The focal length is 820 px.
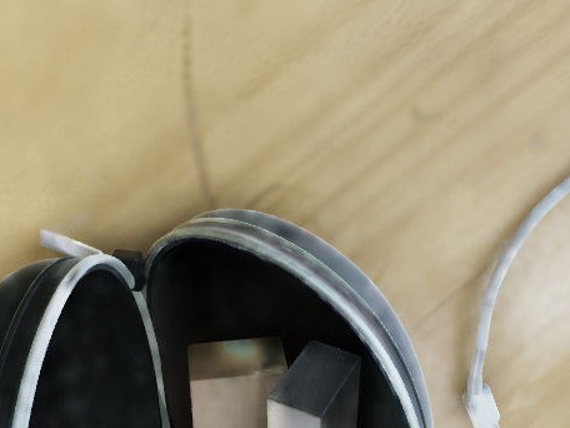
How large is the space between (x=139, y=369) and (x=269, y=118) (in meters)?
0.069

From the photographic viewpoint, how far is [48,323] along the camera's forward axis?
148mm

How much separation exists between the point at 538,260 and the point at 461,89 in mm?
70

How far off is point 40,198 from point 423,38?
0.095 meters

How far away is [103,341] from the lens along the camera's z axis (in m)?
0.193

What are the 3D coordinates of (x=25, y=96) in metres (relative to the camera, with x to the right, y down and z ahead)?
(-0.053, -0.024, 0.170)

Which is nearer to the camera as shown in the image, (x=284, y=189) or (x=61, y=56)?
(x=61, y=56)

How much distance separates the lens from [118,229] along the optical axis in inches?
7.57

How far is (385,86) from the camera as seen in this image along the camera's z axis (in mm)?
197

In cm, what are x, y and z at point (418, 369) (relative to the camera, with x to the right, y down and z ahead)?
(3.0, 3.5, 18.2)

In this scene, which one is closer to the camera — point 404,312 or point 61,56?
point 61,56

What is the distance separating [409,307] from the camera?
0.238m

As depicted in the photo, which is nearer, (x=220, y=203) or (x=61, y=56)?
(x=61, y=56)

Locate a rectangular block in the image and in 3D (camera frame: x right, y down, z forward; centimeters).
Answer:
[301,417], at (0.4, 4.8, 18.9)

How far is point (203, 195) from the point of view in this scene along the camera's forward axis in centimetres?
19.6

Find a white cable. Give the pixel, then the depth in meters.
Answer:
(488,421), 0.267 meters

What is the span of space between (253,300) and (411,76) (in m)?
0.068

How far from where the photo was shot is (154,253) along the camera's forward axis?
17.7 cm

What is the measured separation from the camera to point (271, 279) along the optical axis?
0.201 m
